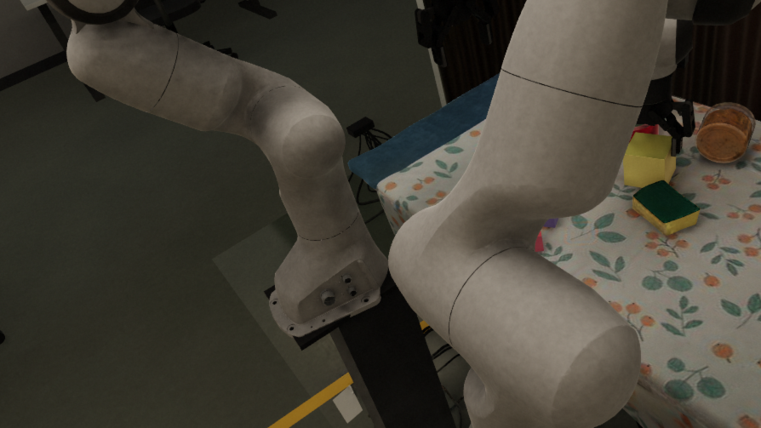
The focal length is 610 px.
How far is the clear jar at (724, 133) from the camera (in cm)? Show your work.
Actual span: about 10.0 cm
Edges: (715, 161), (733, 106)
Apparent span = sqrt((733 - 715)^2 + (161 - 106)^2) = 58 px
Distance = focal length * actual span / apparent span = 610 * 10.0 / 58 = 105.2 cm
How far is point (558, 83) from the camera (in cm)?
42.6
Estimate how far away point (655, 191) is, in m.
1.040
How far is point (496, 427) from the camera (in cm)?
55.2
